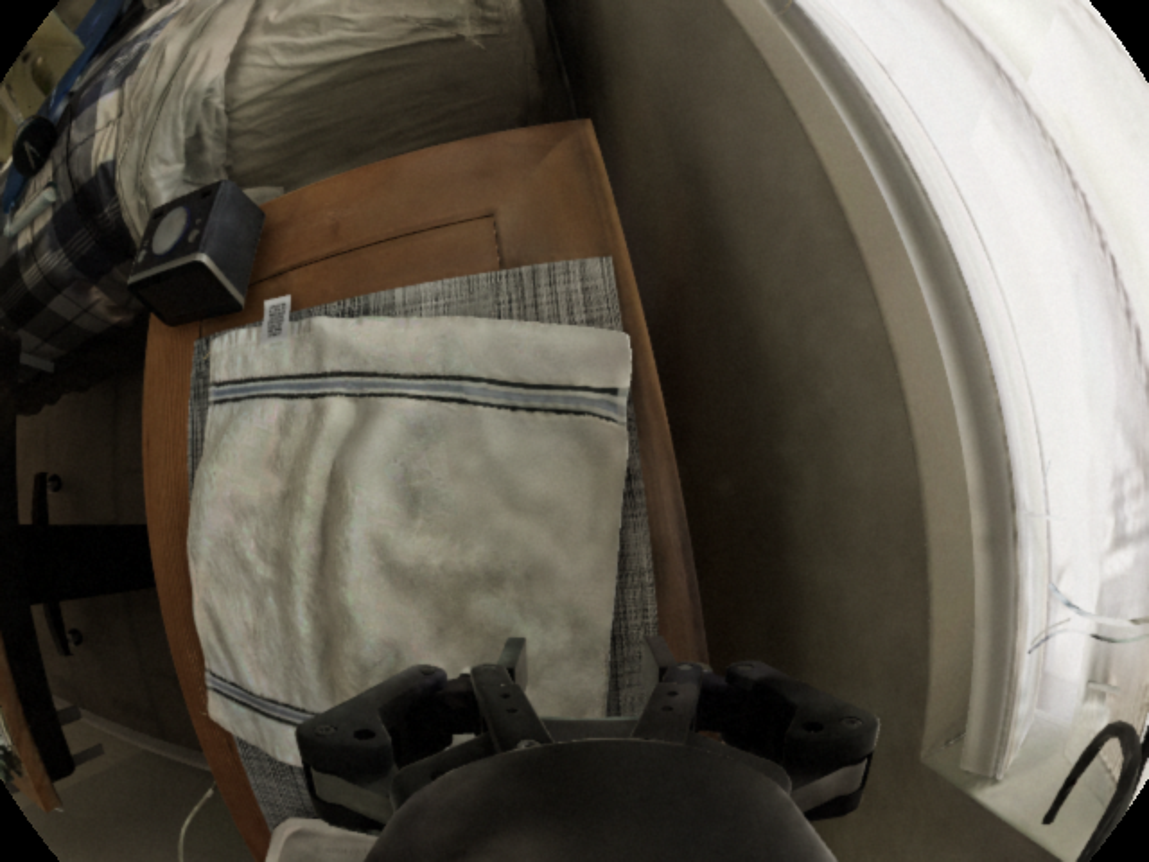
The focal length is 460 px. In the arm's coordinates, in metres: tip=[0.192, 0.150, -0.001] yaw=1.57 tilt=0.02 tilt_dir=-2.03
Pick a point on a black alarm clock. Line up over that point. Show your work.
Black alarm clock: at (175, 268)
Where the gripper would land: (584, 620)
Error right in the image ≈ -0.280 m
Error up in the image ≈ 0.209 m
Image right, in the arm's axes = (cos(yaw), sin(yaw)) = (cos(1.57), sin(1.57)) = (0.001, 1.000)
Image up, in the arm's axes = (-sin(yaw), cos(yaw)) = (-1.000, 0.001)
Move = error right × image right + error up × image up = -0.280 × (0.001, 1.000) + 0.209 × (-1.000, 0.001) = (-0.209, -0.280) m
New position = tip + move = (0.192, 0.150) + (-0.209, -0.280) = (-0.017, -0.130) m
Distance to move = √((-0.209)² + (-0.280)²) = 0.349 m
Lined up before the move (within 0.02 m)? 0.349 ≥ 0.02, so no
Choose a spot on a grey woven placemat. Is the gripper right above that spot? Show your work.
Grey woven placemat: at (561, 288)
Where the gripper would land: (584, 620)
Error right in the image ≈ -0.015 m
Error up in the image ≈ 0.194 m
Image right, in the arm's axes = (cos(yaw), sin(yaw)) = (cos(1.57), sin(1.57)) = (0.001, 1.000)
Image up, in the arm's axes = (-sin(yaw), cos(yaw)) = (-1.000, 0.001)
Move = error right × image right + error up × image up = -0.015 × (0.001, 1.000) + 0.194 × (-1.000, 0.001) = (-0.194, -0.015) m
New position = tip + move = (0.192, 0.150) + (-0.194, -0.015) = (-0.002, 0.135) m
Distance to move = √((-0.194)² + (-0.015)²) = 0.195 m
Lined up (within 0.02 m)? 0.195 ≥ 0.02, so no
